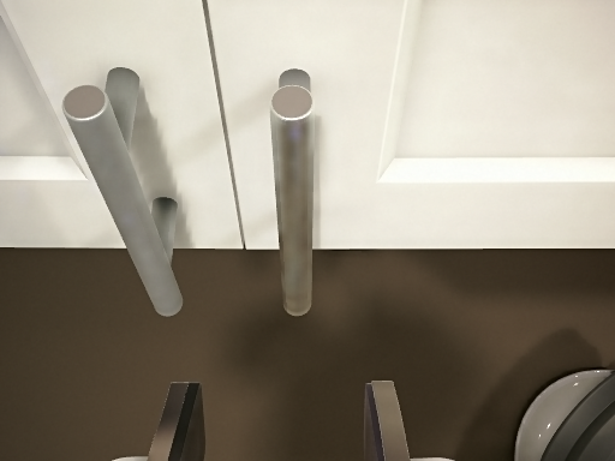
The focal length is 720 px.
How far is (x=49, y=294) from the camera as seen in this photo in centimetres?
79.6

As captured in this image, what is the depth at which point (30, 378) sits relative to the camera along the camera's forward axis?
29.48 inches

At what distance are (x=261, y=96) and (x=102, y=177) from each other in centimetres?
5.8

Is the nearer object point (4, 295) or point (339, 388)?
point (339, 388)

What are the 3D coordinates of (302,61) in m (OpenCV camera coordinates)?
(-0.002, -0.051, 0.215)

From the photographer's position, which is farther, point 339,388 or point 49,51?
point 339,388

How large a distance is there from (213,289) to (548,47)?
0.618 m

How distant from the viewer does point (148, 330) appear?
30.51 inches

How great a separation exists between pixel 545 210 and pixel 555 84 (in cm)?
7.1

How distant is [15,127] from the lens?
0.256 m

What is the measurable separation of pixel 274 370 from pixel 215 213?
0.486 m

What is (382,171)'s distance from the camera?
0.884 feet

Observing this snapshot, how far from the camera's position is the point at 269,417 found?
729mm

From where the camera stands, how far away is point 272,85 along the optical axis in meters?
0.225

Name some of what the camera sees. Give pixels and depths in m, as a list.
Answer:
- white plate (567, 388): 0.721 m

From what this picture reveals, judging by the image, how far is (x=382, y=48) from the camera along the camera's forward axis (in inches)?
8.29

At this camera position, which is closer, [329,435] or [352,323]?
[329,435]

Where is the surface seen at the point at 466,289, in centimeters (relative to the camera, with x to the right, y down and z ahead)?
(17.7, 6.6, 79.9)
